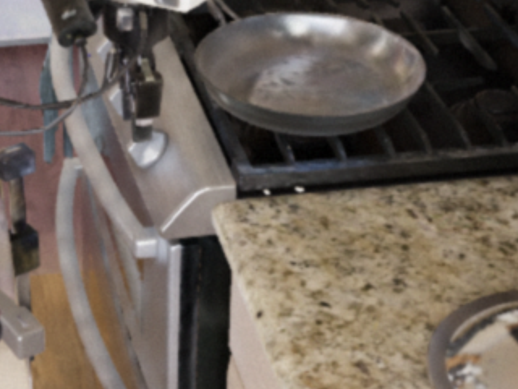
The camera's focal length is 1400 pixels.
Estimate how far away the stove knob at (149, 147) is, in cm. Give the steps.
Real size ≈ 4.9 cm
Opposite edges: (133, 158), (168, 135)
Size in pixels = √((168 − 133)² + (158 − 135)²) = 42 px
Distance = focal length × real size ÷ size in pixels = 1400 × 4.9 ÷ 42 = 163.3 cm
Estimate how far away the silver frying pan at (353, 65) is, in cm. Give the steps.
Real size ≈ 26.4 cm
Opposite edges: (194, 54), (415, 91)
Size in pixels = √((415 − 194)² + (91 − 54)²) = 224 px
Distance = focal length × real size ÷ size in pixels = 1400 × 26.4 ÷ 224 = 165.0 cm
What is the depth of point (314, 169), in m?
1.550
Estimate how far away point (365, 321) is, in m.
1.356
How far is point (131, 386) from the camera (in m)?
1.867
